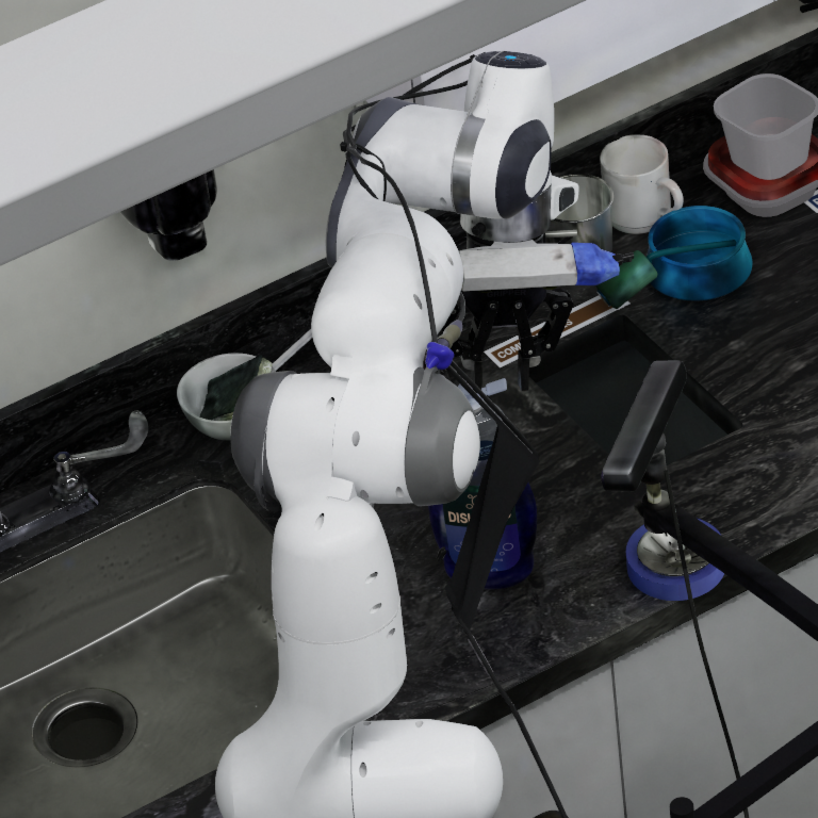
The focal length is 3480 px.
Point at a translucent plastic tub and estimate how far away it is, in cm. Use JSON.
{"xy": [775, 136], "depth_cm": 403.5}
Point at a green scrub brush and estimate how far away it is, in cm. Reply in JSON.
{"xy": [611, 292], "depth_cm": 400.0}
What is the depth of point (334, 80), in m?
2.052
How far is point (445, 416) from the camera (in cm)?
295.6
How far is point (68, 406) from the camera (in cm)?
392.0
